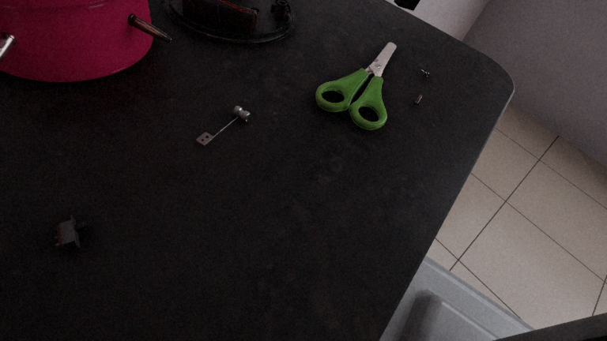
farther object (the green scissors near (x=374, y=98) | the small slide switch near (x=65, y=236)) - the green scissors
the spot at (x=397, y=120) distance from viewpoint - 239 mm
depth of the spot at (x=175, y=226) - 153 mm
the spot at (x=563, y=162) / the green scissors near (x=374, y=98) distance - 1705 mm
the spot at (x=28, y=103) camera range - 178 mm
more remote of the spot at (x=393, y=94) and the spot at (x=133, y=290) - the spot at (x=393, y=94)
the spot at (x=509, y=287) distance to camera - 1001 mm
